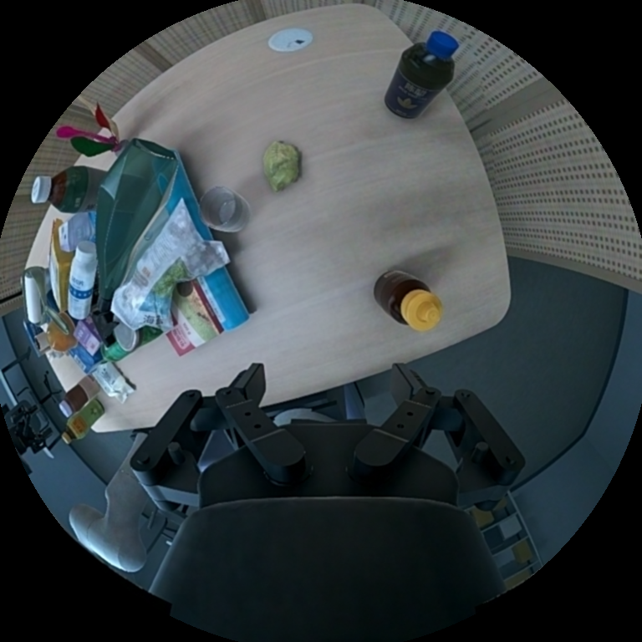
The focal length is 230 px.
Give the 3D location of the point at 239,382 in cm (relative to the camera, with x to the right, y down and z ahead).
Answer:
(-4.4, 3.3, 11.6)

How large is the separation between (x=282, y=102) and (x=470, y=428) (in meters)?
0.41

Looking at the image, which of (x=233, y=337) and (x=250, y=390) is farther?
(x=233, y=337)

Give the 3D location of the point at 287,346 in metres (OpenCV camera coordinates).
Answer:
(-0.052, 0.039, 0.348)

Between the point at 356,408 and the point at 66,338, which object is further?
the point at 356,408

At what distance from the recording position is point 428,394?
0.323 ft

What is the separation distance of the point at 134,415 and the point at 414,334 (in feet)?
2.32

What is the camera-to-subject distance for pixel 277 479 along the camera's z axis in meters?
0.05

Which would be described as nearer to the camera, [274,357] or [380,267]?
[380,267]

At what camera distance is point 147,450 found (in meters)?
0.06

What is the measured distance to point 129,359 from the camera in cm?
37.4

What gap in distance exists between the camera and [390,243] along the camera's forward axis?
0.29m

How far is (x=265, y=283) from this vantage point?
1.034 ft

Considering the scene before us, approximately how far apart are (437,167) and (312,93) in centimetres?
21.4

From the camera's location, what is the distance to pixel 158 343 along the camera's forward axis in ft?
1.17

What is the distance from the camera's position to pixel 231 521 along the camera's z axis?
0.02 meters

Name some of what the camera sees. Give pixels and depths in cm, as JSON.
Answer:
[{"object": "brown bottle", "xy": [75, 400], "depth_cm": 31.4}, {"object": "clear cup", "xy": [216, 204], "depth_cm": 25.2}, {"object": "dark green translucent bottle", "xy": [125, 216], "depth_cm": 17.4}]

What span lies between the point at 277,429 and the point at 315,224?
0.890 feet
